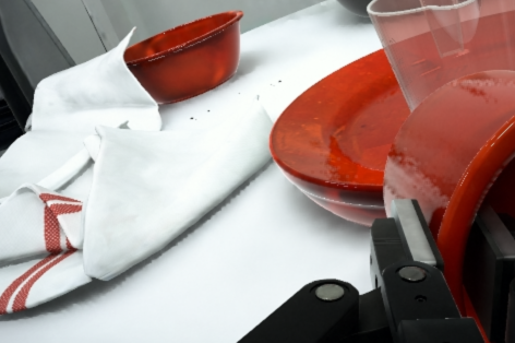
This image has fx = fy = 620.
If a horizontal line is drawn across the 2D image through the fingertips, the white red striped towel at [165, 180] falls above it.
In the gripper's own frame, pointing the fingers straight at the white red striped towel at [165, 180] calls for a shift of 12.8cm to the left and 7.5cm down.
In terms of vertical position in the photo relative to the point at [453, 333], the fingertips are further up.
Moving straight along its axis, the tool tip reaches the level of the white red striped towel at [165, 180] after 23.1cm.
